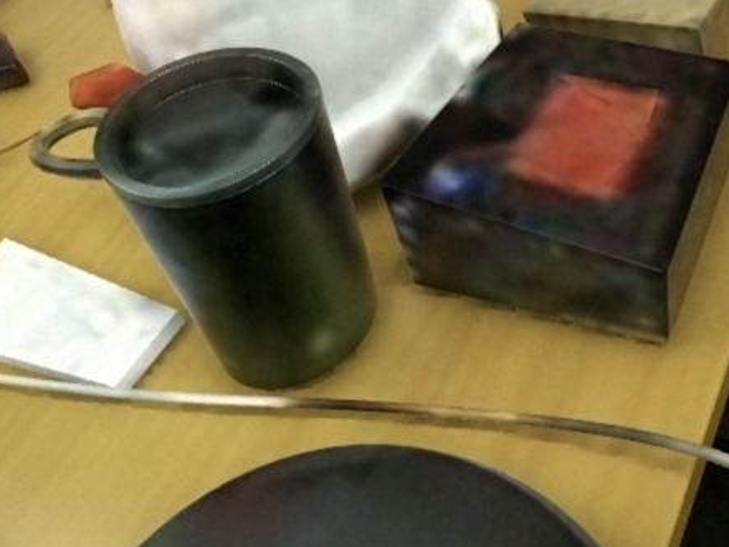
Prompt: From where this photo was taken, how far away is the black box at (506, 204)? No need to be exact. Answer in a sentence.
Response: The camera sees the black box at (506, 204) at a depth of 14 inches.

Prompt: Estimate how far from the lens the dark mug at (271, 210) is. No need to be exact. Answer in a sentence.
Response: Relative to the camera, the dark mug at (271, 210) sits at a depth of 12 inches.

Prompt: What's the z-distance of point (306, 38) from the camera? No need to be exact. Answer in a sentence.
Response: Seen from the camera, point (306, 38) lies at a depth of 15 inches.

Prompt: How far away from the viewer does point (296, 486) sit? No need to be exact. Tell me briefly.
Response: The z-distance from the camera to point (296, 486) is 12 inches.

Prompt: How far off is the dark mug at (271, 210) from the black box at (506, 204)? No need to be exact. Answer in a sentence.
Response: The vector from the black box at (506, 204) to the dark mug at (271, 210) has a length of 4 inches.

Prompt: How much farther off is point (32, 223) than point (547, 243)? No need to be exact. Answer in a sentence.
Response: The distance from the camera to point (32, 223) minus the distance to point (547, 243) comes out to 7 inches.

